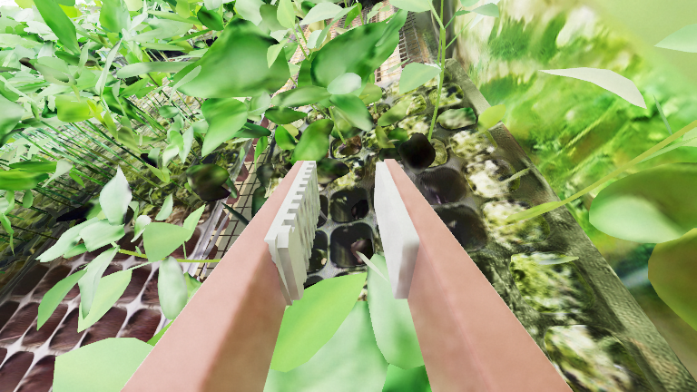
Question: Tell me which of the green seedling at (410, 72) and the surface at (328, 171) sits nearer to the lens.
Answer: green seedling at (410, 72)

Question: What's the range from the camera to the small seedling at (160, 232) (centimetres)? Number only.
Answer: 10.4

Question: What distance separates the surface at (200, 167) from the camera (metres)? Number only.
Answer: 0.136

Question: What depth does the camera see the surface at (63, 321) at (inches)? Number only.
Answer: 8.3

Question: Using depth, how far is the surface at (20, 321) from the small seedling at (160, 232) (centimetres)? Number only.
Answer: 33.5

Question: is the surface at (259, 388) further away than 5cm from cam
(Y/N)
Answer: N

